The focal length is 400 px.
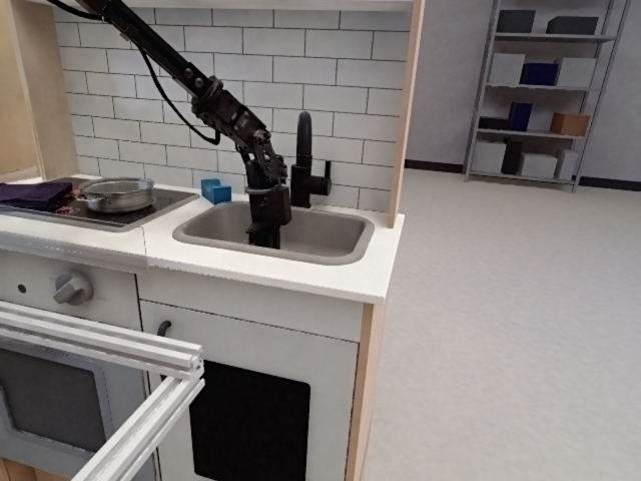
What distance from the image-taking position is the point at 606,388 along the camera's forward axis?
4.280 feet

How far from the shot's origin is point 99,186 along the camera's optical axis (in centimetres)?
60.9

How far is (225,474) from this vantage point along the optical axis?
0.547 metres

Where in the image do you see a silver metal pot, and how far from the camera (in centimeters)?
[100, 198], 53.3 centimeters

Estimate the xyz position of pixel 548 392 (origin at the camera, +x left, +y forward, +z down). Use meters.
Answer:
(-0.717, 1.272, 0.477)

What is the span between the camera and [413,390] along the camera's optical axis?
1248mm

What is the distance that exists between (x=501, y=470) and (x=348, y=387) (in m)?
0.802

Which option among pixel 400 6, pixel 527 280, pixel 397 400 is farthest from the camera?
pixel 527 280

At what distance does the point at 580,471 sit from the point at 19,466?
1.238m

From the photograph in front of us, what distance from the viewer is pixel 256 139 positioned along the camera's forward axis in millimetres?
478

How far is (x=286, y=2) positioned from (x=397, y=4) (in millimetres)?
143

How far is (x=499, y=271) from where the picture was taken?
2117 millimetres

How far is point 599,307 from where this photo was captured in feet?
5.936

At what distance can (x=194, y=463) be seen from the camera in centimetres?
55.6

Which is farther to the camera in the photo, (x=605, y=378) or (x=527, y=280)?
(x=527, y=280)

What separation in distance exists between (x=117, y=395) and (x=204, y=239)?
25.9cm

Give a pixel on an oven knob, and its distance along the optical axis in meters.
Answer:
(73, 279), 0.480 meters

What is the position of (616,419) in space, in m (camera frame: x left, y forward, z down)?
(-0.864, 1.180, 0.522)

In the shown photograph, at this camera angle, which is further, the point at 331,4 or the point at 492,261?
the point at 492,261
